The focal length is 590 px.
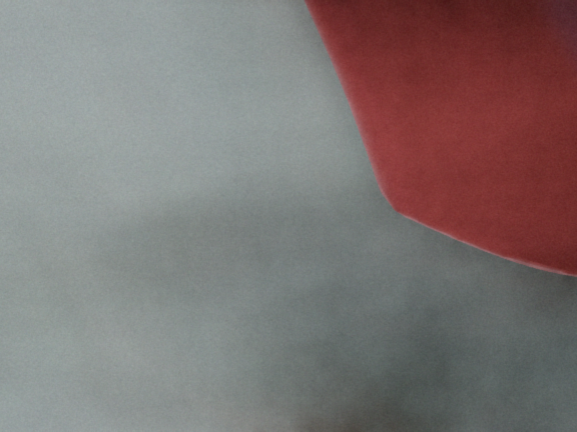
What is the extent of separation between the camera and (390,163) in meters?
0.061

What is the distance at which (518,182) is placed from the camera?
61mm

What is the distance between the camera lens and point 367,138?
62 mm

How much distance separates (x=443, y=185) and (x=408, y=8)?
0.020 m

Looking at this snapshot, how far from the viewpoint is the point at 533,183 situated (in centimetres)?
6.2

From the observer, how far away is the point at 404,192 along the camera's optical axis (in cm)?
6.3

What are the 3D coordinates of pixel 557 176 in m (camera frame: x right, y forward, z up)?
(0.028, 0.061, 0.004)

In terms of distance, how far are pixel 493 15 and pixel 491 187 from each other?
1.9 cm

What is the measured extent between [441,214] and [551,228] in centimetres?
1.3

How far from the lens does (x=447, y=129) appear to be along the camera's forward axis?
0.058 m

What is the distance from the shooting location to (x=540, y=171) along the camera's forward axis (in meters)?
0.060

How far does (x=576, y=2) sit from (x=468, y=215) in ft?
0.080

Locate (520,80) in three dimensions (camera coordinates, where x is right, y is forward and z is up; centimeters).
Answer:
(2.1, 5.3, 1.2)

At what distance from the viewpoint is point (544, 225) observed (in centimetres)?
6.6

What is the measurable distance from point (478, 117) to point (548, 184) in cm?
1.2

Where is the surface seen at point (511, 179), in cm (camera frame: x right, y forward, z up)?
(2.3, 6.1, 0.4)

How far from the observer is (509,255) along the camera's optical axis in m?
0.069
